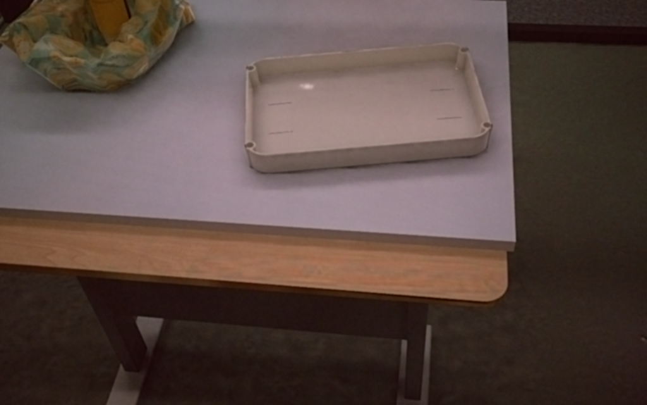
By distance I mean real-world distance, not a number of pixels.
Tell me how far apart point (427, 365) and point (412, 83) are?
2.158ft

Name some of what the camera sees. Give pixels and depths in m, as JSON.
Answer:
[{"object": "cream plastic tray", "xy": [381, 107], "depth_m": 1.035}]

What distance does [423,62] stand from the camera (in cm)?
109.6

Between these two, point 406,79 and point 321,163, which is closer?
point 321,163

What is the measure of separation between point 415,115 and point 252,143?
0.23 m

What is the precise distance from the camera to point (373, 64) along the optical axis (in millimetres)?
1094

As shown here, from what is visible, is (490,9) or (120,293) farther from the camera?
(120,293)

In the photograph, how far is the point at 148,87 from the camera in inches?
43.68

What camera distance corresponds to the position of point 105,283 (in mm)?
1298

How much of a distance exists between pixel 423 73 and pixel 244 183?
1.042 feet

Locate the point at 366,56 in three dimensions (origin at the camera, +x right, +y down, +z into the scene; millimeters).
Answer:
(63, -212, 1082)

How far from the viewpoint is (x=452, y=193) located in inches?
36.70

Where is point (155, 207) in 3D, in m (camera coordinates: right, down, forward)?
(-0.213, 0.006, 0.946)

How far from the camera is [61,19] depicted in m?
1.11

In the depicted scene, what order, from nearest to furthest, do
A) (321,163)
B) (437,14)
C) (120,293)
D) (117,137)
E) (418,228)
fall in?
(418,228)
(321,163)
(117,137)
(437,14)
(120,293)

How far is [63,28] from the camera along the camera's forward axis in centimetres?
110.6

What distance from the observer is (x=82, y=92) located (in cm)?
111.0

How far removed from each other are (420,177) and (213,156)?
10.95 inches
